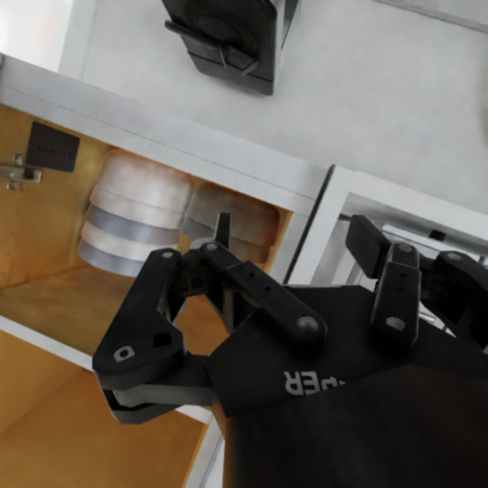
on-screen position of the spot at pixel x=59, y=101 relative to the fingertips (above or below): Above.
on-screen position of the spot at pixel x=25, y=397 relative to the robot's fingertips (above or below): Below.
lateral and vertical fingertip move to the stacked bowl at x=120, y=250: 22.2 centimetres to the left / 15.9 centimetres down.
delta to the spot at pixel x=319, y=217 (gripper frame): 4.3 centimetres to the right / 2.6 centimetres down / 6.1 centimetres forward.
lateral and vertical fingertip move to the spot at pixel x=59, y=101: 21.8 centimetres to the left / 6.2 centimetres up.
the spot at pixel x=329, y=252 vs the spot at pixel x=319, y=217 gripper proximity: The spot at pixel x=319, y=217.
